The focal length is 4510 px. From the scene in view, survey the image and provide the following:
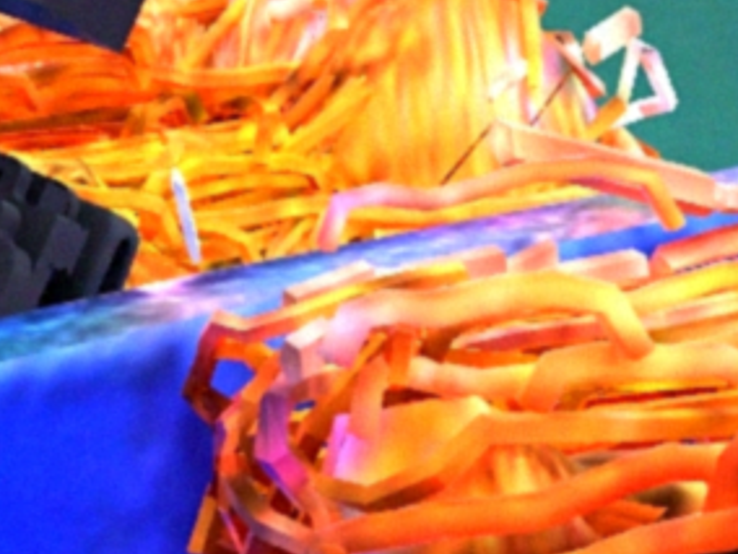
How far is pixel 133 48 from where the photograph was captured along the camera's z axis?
1.06 meters

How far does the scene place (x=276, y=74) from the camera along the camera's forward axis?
1.12 metres

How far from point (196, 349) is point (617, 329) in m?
0.10

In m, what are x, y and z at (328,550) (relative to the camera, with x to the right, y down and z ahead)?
(-0.006, 0.041, 0.670)

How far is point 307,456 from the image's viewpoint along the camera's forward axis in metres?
0.69

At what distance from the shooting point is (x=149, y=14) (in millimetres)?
1162

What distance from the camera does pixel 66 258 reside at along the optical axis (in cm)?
81.4

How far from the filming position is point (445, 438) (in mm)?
673

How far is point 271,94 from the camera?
112.4 cm

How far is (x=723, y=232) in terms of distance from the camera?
770 mm

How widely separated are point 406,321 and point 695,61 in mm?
670

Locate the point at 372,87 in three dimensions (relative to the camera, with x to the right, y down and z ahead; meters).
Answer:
(0.001, -0.047, 1.111)

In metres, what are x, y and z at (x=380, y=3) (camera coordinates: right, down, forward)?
(0.003, -0.067, 1.118)

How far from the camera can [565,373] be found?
674 mm
